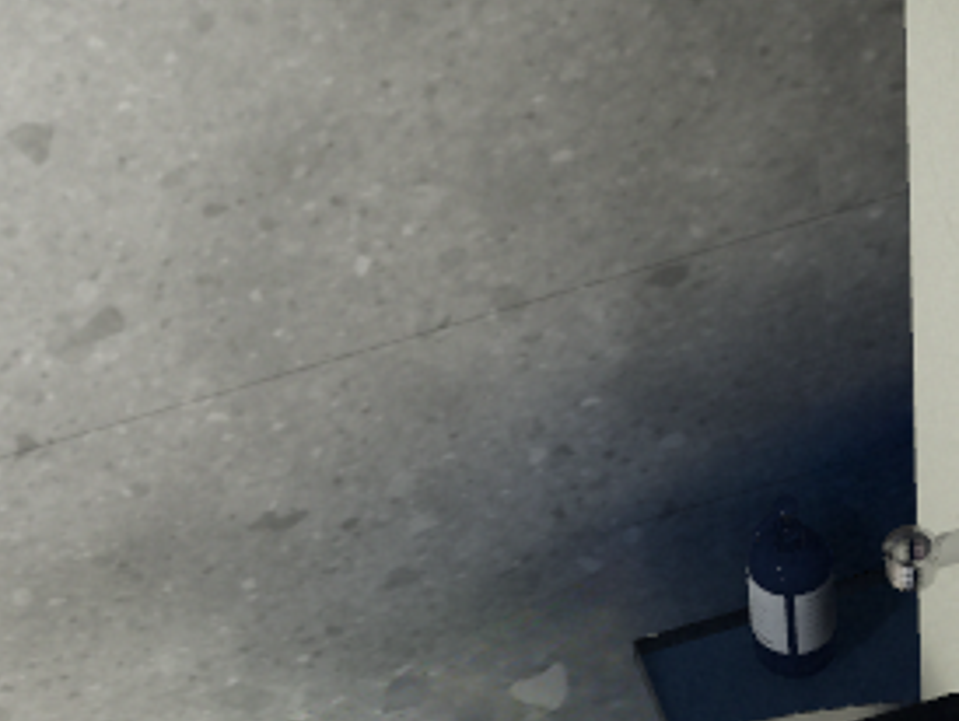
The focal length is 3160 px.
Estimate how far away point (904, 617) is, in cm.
277.5
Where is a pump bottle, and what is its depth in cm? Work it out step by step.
Position in the image: (810, 596)
Edge pixels: (749, 605), (835, 597)
Size in the image = √((835 - 749)² + (605 - 597)²) = 86 px
Actual size ≈ 7.2 cm
Depth = focal length × actual size / size in the image = 3160 × 7.2 / 86 = 264.6 cm
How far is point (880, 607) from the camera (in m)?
2.788
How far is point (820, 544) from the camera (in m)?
2.671
